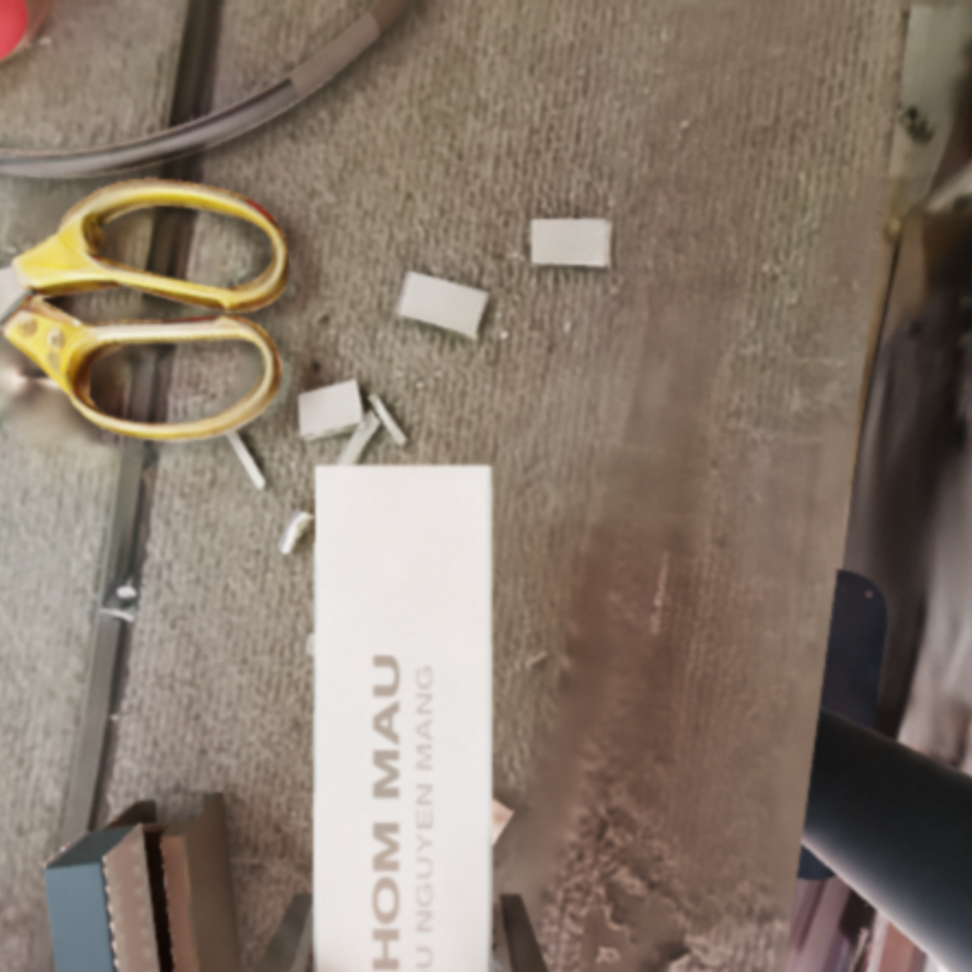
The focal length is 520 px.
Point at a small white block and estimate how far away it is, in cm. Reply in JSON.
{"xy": [441, 307], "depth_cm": 19.0}
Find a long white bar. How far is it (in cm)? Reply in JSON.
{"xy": [399, 964], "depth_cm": 9.5}
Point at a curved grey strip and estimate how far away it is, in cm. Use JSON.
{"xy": [241, 110], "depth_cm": 18.8}
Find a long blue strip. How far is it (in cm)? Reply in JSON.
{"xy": [123, 933], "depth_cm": 14.9}
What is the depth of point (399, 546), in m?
0.096
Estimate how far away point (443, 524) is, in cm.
9.6
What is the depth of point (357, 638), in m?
0.096
